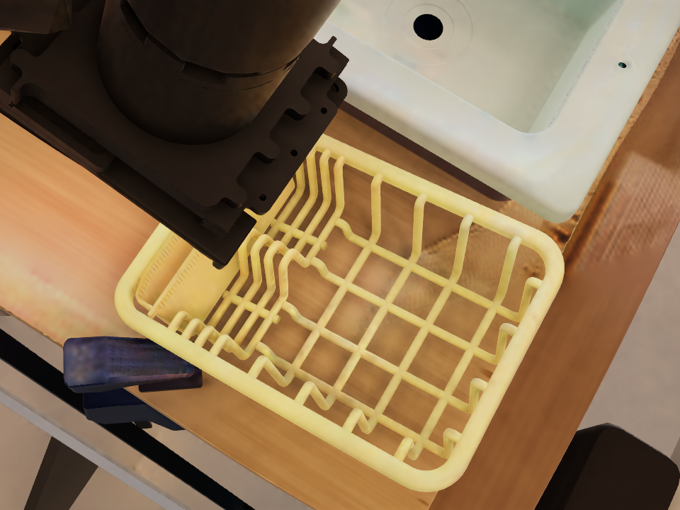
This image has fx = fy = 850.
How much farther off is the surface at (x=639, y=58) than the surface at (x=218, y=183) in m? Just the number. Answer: 0.151
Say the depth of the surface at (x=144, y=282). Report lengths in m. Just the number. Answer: 0.405
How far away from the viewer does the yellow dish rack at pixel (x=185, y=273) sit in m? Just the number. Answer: 0.407
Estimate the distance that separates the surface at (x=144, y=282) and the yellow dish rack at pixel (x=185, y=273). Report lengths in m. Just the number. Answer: 0.019
